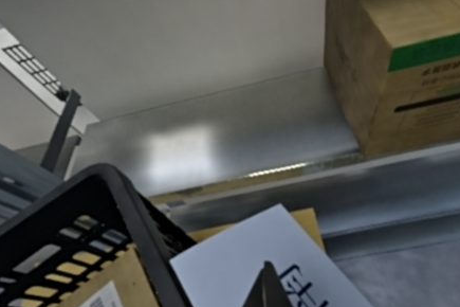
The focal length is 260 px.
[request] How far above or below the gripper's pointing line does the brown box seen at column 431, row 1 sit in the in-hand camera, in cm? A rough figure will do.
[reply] up 14 cm
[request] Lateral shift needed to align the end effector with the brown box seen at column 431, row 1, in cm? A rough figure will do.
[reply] right 15 cm
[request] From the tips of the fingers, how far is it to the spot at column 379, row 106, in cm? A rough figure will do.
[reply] 24 cm
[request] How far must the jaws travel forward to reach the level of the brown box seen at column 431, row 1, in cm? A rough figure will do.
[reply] 20 cm
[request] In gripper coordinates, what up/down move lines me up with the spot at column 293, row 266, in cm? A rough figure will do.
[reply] down 9 cm
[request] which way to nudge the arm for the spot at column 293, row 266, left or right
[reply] right
